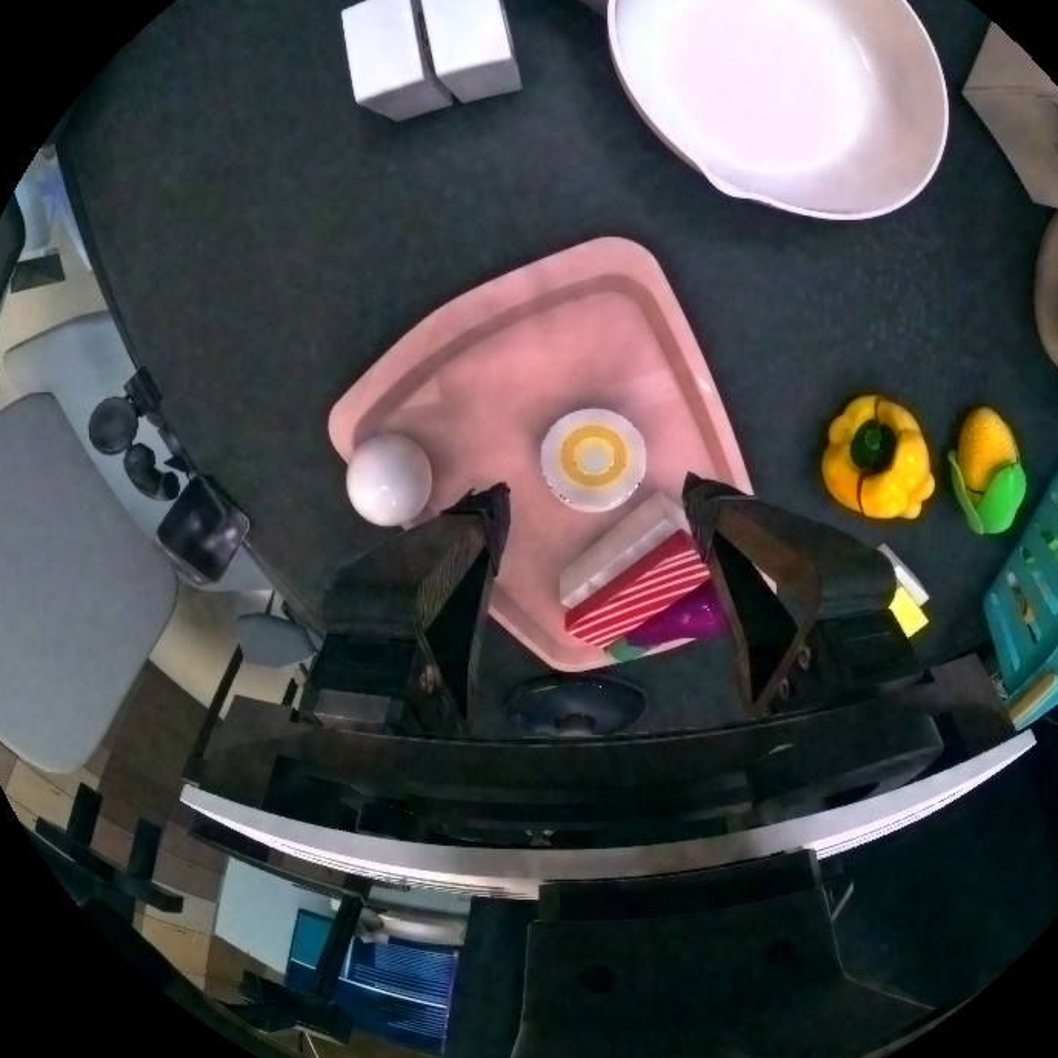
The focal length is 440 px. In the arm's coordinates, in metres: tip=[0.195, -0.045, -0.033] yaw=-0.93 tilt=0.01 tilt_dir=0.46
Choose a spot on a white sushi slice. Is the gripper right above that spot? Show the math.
White sushi slice: pixel (468, 28)
Going straight down, the gripper lands at: (592, 467)
Gap right in the image ~ -0.033 m
Gap up in the image ~ 0.145 m
Image right, in the arm's axes = (cos(yaw), sin(yaw)) = (cos(-0.93), sin(-0.93)) = (0.598, -0.802)
Image up, in the arm's axes = (-sin(yaw), cos(yaw)) = (0.802, 0.598)
Move = gap right * image right + gap up * image up = -0.033 * (0.598, -0.802) + 0.145 * (0.802, 0.598) = (0.097, 0.113) m
New position = tip + move = (0.195, -0.045) + (0.097, 0.113) = (0.292, 0.068) m
Length of the move = sqrt(0.097**2 + 0.113**2) = 0.149 m
Lined up (within 0.02 m)? 0.149 >= 0.02, so no
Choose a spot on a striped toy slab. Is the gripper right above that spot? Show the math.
Striped toy slab: pixel (602, 626)
Going straight down, the gripper lands at: (592, 467)
Gap right in the image ~ 0.005 m
Gap up in the image ~ -0.086 m
Image right, in the arm's axes = (cos(yaw), sin(yaw)) = (cos(-0.93), sin(-0.93)) = (0.598, -0.802)
Image up, in the arm's axes = (-sin(yaw), cos(yaw)) = (0.802, 0.598)
Move = gap right * image right + gap up * image up = 0.005 * (0.598, -0.802) + (-0.086) * (0.802, 0.598) = (-0.066, -0.055) m
New position = tip + move = (0.195, -0.045) + (-0.066, -0.055) = (0.129, -0.100) m
Length of the move = sqrt((-0.066)**2 + (-0.055)**2) = 0.086 m
Lined up (within 0.02 m)? 0.086 >= 0.02, so no
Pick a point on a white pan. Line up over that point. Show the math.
White pan: pixel (777, 73)
Going straight down, the gripper lands at: (592, 467)
Gap right in the image ~ 0.067 m
Gap up in the image ~ 0.151 m
Image right, in the arm's axes = (cos(yaw), sin(yaw)) = (cos(-0.93), sin(-0.93)) = (0.598, -0.802)
Image up, in the arm's axes = (-sin(yaw), cos(yaw)) = (0.802, 0.598)
Move = gap right * image right + gap up * image up = 0.067 * (0.598, -0.802) + 0.151 * (0.802, 0.598) = (0.161, 0.037) m
New position = tip + move = (0.195, -0.045) + (0.161, 0.037) = (0.356, -0.008) m
Length of the move = sqrt(0.161**2 + 0.037**2) = 0.165 m
Lined up to begin with (within 0.02 m)? 0.165 >= 0.02, so no
